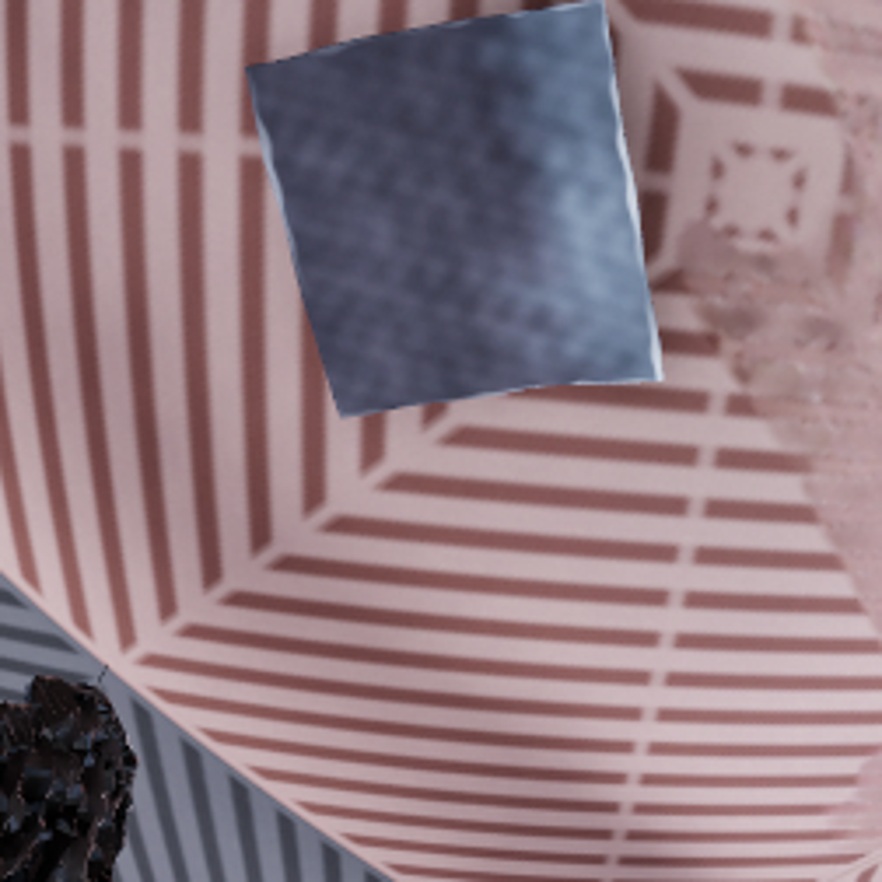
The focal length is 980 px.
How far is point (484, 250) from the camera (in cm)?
18.8
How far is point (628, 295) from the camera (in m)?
0.186
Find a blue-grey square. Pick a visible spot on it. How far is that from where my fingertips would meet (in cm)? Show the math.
Where the fingertips would meet: at (543, 763), depth ≈ 9.2 cm
Blue-grey square: at (509, 253), depth ≈ 18.8 cm
Ahead = object depth − fingertip depth = 18.8 − 9.2 = 9.6 cm
Right of the fingertips ≈ -0.6 cm
Down from the fingertips ≈ -5.8 cm
Straight-line distance = √(ahead² + right² + down²) = √(9.6² + (-0.6)² + (-5.8)²) = 11.2 cm
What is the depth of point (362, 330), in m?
0.195
